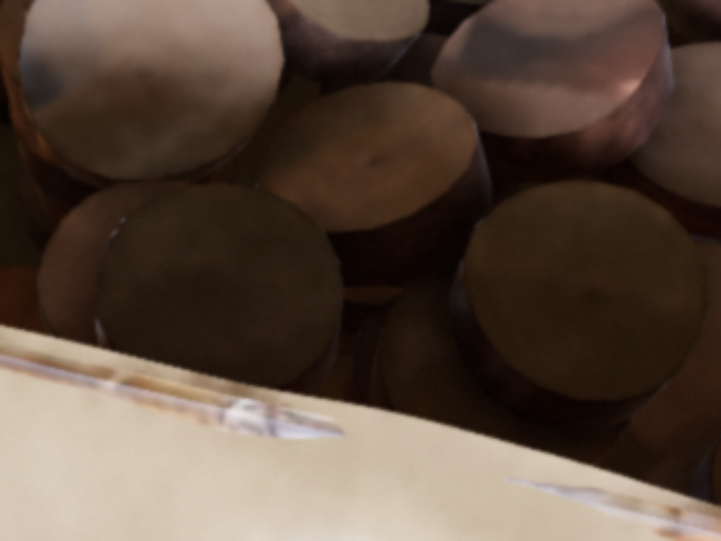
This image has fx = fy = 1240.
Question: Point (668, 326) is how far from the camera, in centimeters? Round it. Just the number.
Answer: 28

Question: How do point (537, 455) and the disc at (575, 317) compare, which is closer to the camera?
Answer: point (537, 455)

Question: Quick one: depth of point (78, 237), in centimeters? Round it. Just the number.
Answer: 30

